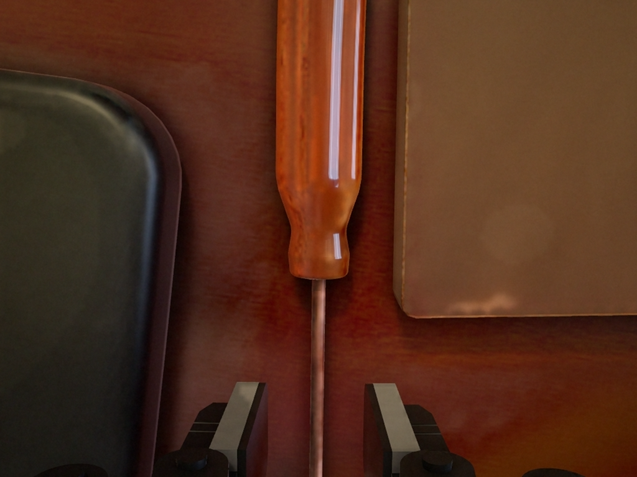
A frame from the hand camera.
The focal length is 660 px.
Which way is the point at <414, 94>, left or right of the gripper jaws?
[A] left [B] right
B
Which way is the point at <572, 281>, left or right of the gripper jaws?
[A] right [B] left
A
Which way is the point at <127, 42>, left or right of the gripper jaws?
[A] right [B] left
B
In the wrist camera, up or down from the end effector centerline, how far is the orange handled screwdriver near <308, 61>?
[A] down 0.085 m [B] up 0.085 m
B
How far off is the point at <572, 281> from whoever took this picture?
[A] 0.175 m [B] 0.067 m [C] 0.283 m [D] 0.108 m
A
